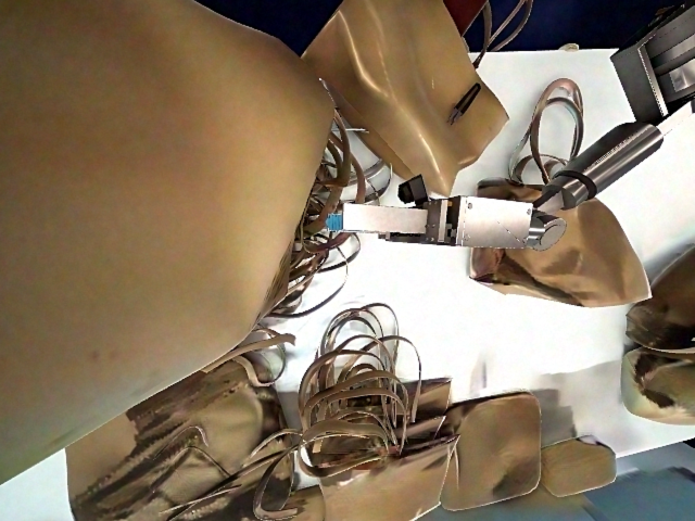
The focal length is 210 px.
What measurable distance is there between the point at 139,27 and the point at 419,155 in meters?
0.363

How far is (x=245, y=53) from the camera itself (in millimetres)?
159

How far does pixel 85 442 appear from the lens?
1.304 feet

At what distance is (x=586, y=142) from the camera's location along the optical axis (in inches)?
20.24

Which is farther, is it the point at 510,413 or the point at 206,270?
the point at 510,413

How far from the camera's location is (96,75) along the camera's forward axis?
10.2 cm

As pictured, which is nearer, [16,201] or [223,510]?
[16,201]

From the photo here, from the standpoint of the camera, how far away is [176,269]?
0.442 ft

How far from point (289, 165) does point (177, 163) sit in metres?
0.086

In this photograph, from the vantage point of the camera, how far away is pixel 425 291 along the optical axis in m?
0.515

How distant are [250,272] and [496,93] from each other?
652 mm

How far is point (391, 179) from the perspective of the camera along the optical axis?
47.0 cm

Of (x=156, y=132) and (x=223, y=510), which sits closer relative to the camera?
(x=156, y=132)

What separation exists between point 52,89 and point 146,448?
61.3 cm

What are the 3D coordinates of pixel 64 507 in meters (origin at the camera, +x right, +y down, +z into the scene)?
(-0.661, 0.578, 0.480)

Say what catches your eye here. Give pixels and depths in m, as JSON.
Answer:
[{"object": "tan bag", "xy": [416, 67], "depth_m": 0.364}, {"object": "tote bag", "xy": [355, 495], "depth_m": 0.471}]

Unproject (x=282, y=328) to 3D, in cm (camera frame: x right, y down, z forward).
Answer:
(-15.3, 16.0, 48.6)

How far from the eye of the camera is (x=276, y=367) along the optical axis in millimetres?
496
